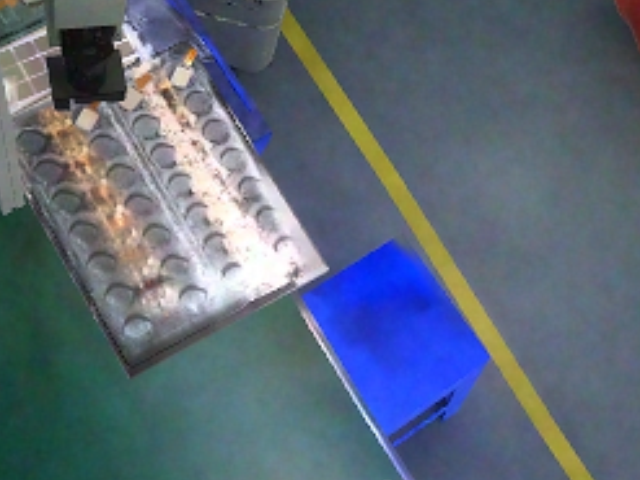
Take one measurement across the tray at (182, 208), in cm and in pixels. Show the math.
Physical span ≈ 32.7 cm
Opposite edges: (59, 256), (253, 146)
Span in pixels = √((253 − 59)² + (256 − 146)²) = 223 px
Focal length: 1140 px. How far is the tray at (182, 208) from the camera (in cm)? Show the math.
Distance = focal length × physical span ÷ span in pixels = 1140 × 32.7 ÷ 223 = 167.2 cm
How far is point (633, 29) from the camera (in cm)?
278.6
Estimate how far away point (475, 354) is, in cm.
200.1
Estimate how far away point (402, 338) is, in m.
1.983
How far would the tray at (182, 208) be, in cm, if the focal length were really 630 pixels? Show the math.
Distance = focal length × physical span ÷ span in pixels = 630 × 32.7 ÷ 223 = 92.4 cm
